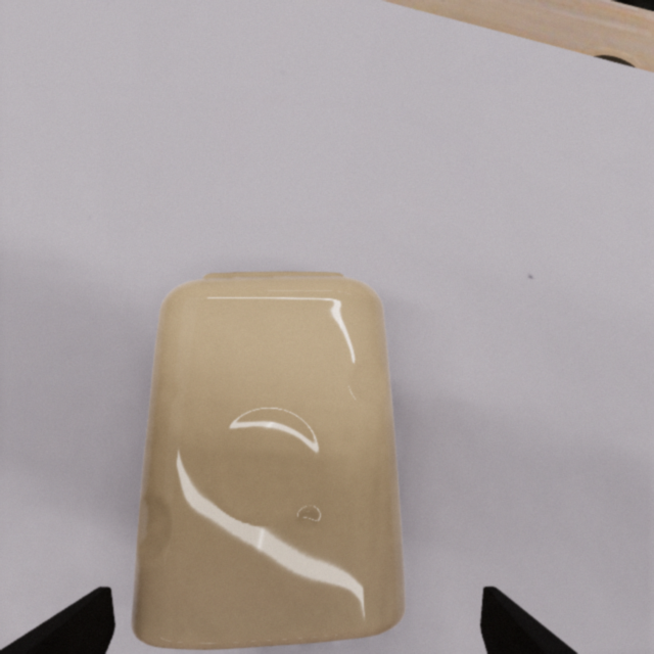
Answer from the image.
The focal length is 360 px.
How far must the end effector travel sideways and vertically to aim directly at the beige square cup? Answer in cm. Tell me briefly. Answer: Jog 0.2 cm right and 3.8 cm up.
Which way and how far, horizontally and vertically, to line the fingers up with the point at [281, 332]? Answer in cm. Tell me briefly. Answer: Slide 0.6 cm left and 7.0 cm up.
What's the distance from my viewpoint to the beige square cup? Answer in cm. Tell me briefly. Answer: The beige square cup sits about 10.7 cm away.
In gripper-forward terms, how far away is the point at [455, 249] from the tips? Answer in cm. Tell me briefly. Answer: 13.8 cm ahead.
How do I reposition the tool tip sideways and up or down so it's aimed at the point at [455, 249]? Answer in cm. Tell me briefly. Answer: The offset is 8.5 cm right and 10.0 cm up.
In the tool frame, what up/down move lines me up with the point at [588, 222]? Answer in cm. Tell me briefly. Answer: Go 11.7 cm up.
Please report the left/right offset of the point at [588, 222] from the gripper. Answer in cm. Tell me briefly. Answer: Roughly 16.9 cm right for the point at [588, 222].
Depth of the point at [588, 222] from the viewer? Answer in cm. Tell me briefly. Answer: Looks like 22.3 cm.
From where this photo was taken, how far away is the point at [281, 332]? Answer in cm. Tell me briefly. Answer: 11.4 cm from the camera.
